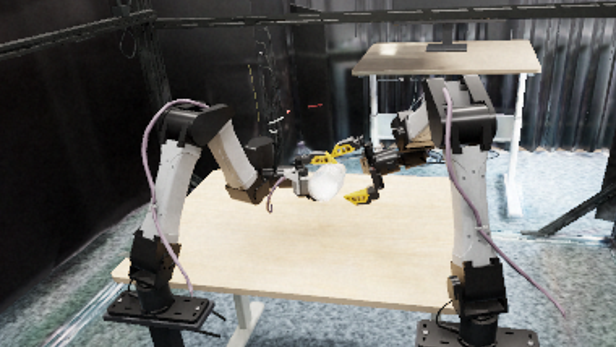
Question: Tell me if the spot at pixel (188,55) is beyond 2m from the camera. True or false?
Answer: True.

Question: Range to the spot at pixel (242,226)? No need to be exact.
Answer: ~1.3m.

Question: how far between the spot at pixel (453,143) and the spot at pixel (133,328)
No need to be exact.
Answer: ~1.5m.

Question: So how far away from us is the spot at pixel (279,59) in this picture? No need to be exact.
Answer: ~2.8m.

Question: What depth does the camera see the spot at pixel (133,328) at? No need to be exact.
Answer: ~1.9m.

Question: Checking: how far is the spot at pixel (88,315) from my camera right now? No need to be exact.
Answer: ~1.9m.

Question: Which of the two, the spot at pixel (513,302) or the spot at pixel (453,143), is further from the camera?
Answer: The spot at pixel (513,302).

